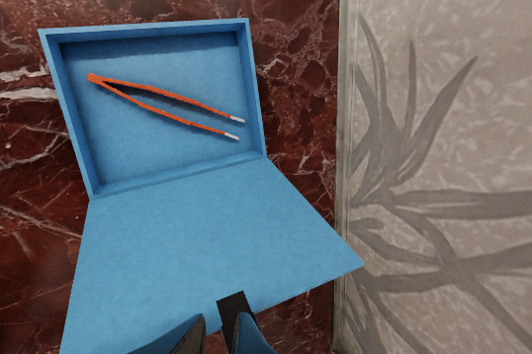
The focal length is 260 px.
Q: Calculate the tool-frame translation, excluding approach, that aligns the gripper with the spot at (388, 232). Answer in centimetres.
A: It's 20.5 centimetres right and 4.9 centimetres down.
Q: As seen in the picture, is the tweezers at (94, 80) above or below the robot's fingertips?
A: The tweezers at (94, 80) appears above the robot's fingertips in the picture.
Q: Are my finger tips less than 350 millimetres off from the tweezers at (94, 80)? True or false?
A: true
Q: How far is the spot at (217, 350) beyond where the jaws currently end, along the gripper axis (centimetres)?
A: 23.8 centimetres more.
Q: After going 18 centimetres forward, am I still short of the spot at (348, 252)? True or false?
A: false
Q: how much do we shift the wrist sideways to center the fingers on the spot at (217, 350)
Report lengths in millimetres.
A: Roughly 30 millimetres left for the spot at (217, 350).
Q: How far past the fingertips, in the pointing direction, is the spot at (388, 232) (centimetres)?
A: About 27.1 centimetres along the axis.
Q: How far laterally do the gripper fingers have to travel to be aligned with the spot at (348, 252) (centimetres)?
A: For the spot at (348, 252): 7.4 centimetres right.
